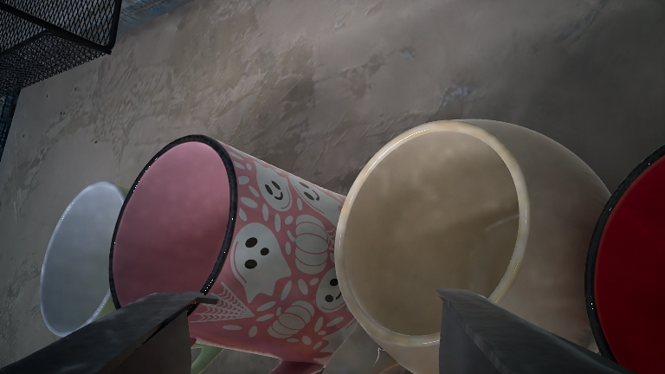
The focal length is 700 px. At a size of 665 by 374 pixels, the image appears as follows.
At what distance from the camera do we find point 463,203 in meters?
0.317

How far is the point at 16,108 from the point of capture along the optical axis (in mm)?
796

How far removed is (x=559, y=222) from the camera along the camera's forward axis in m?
0.222

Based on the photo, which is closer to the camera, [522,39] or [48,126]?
[522,39]

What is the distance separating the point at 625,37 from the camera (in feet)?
1.036

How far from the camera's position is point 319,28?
0.468 metres

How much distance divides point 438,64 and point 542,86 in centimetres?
6.8

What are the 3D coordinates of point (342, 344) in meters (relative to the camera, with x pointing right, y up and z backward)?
(0.004, -0.060, -0.267)

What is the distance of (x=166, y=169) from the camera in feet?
1.074

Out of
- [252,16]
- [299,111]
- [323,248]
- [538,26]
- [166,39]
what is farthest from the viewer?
[166,39]

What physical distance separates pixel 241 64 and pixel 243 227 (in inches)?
10.55

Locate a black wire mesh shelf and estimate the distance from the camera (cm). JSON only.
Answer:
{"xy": [91, 44], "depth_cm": 47.5}

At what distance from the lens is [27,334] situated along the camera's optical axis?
61.2 cm

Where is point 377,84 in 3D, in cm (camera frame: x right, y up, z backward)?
(2.6, 6.0, -41.4)

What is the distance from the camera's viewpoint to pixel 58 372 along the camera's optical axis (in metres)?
0.061

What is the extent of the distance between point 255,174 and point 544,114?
0.461 ft

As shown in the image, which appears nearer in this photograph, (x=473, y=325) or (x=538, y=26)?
(x=473, y=325)

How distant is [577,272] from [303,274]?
116 millimetres
